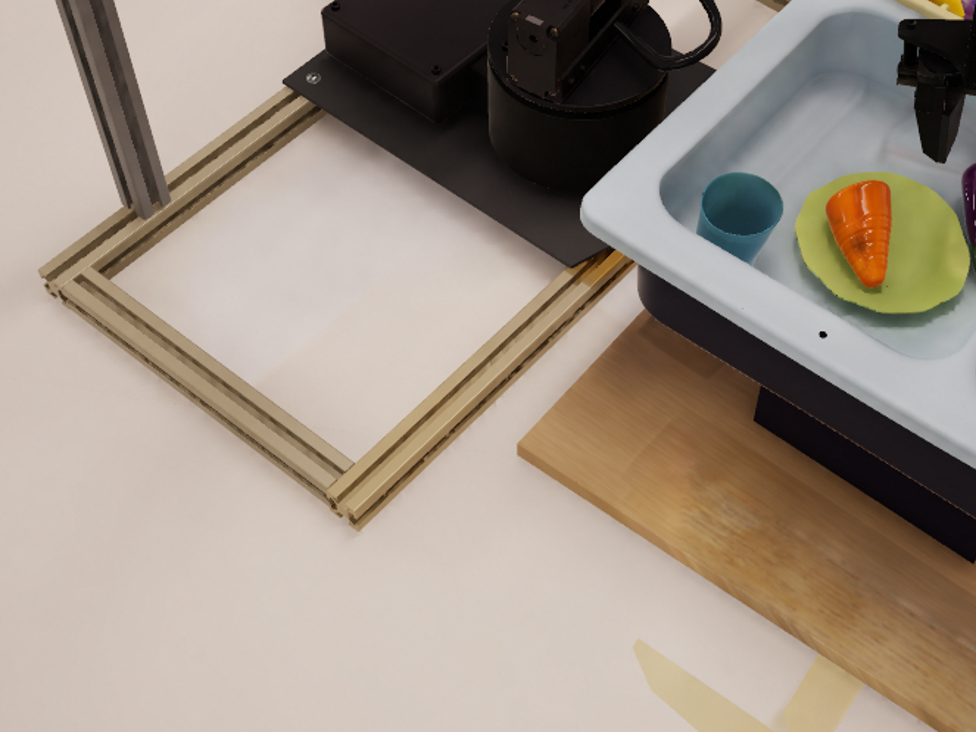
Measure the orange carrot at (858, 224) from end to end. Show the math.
True size ≈ 4.5 cm
Edges: (858, 182), (858, 278)
Size in the image = 278 - 182 = 96 px
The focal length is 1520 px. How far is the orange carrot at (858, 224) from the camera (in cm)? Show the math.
Distance from the camera = focal length × true size / size in the image = 1520 × 4.5 / 96 = 71.2 cm
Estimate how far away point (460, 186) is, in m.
0.853
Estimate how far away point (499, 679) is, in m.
0.710
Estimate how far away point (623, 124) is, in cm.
81.1
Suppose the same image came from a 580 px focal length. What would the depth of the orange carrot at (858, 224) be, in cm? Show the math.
Distance from the camera = focal length × true size / size in the image = 580 × 4.5 / 96 = 27.2 cm
